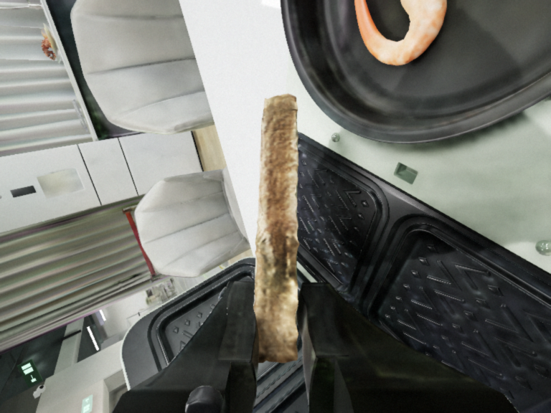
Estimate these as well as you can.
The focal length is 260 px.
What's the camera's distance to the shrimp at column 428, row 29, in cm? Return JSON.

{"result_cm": 12.2}

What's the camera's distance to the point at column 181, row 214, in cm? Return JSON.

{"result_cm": 130.9}

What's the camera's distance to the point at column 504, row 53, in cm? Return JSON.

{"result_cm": 11.1}

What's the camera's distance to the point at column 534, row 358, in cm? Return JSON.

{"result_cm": 13.4}

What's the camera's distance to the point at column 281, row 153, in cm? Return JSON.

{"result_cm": 11.0}

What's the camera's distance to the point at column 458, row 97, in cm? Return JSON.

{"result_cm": 12.9}

